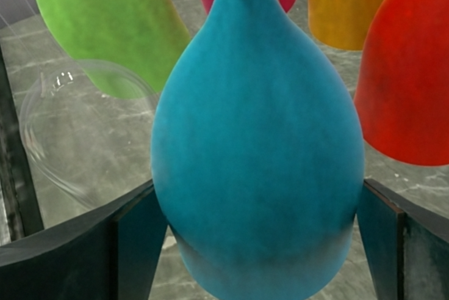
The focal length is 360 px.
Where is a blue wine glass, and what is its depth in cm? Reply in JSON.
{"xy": [249, 200], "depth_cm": 9.7}
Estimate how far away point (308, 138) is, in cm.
9.4
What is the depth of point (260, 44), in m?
0.085
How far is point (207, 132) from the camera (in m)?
0.092
